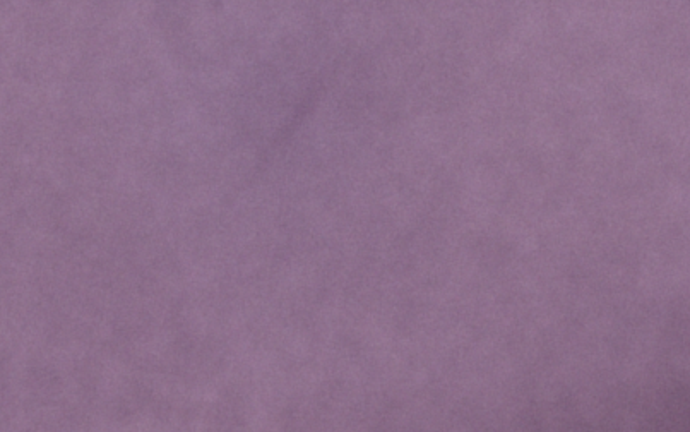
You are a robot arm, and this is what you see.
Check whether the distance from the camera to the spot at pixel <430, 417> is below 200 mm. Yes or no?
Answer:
yes
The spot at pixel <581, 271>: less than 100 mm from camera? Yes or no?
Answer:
yes
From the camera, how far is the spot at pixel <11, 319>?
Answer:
65 mm
